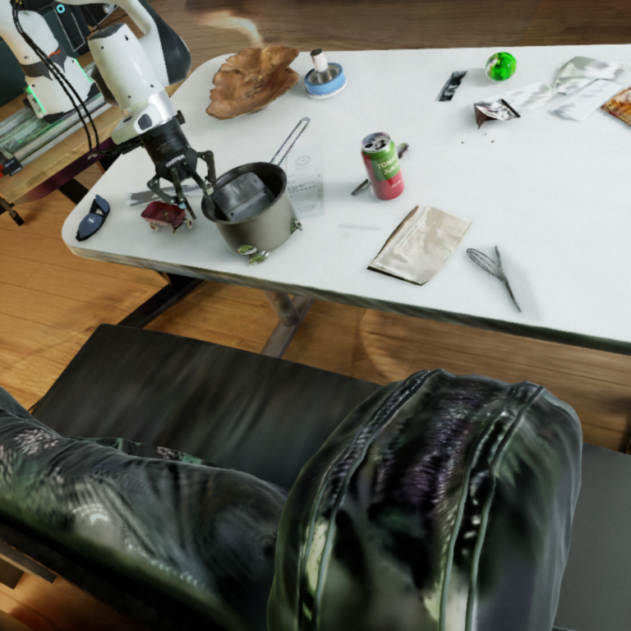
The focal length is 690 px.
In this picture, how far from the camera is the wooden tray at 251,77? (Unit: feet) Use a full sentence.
The range from the camera to the wooden tray at 251,77 is 5.8 feet.
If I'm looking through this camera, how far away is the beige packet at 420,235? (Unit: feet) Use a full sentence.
The range from the camera to the beige packet at 420,235 is 4.1 feet.
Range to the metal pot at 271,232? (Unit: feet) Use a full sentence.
The metal pot at 271,232 appears at a camera distance of 4.3 feet.
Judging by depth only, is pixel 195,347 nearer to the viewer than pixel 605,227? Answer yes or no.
No.
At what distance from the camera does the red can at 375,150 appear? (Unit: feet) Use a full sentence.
Seen from the camera, the red can at 375,150 lies at a depth of 4.1 feet.
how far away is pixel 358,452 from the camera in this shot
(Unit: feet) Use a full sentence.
The distance from the camera to pixel 358,452 is 2.8 feet.
